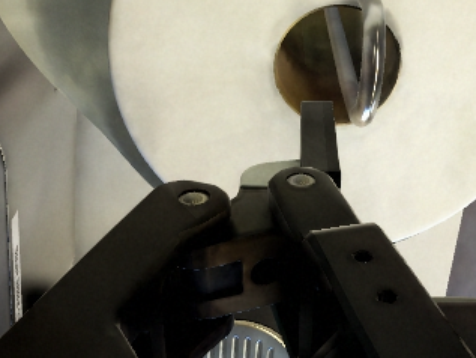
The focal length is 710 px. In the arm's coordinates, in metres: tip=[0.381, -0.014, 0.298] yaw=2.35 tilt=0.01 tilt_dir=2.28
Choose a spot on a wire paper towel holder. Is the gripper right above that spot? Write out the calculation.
Wire paper towel holder: at (365, 92)
Going straight down, the gripper lands: above the picture
Offset right in the picture ~ -0.008 m
Offset up in the picture ~ -0.001 m
Picture right, in the arm's axes = (cos(yaw), sin(yaw)) = (cos(2.35), sin(2.35)) = (-0.703, 0.711)
Picture up, in the arm's axes = (-sin(yaw), cos(yaw)) = (-0.711, -0.703)
Move = offset right * picture right + offset up * picture up = -0.008 * (-0.703, 0.711) + (-0.001) * (-0.711, -0.703) = (0.006, -0.005) m
Goal = tip + move = (0.381, -0.014) + (0.006, -0.005) = (0.387, -0.019) m
Distance to move = sqrt(0.006**2 + (-0.005)**2) = 0.008 m
Lined up (within 0.02 m)? 0.008 < 0.02, so yes
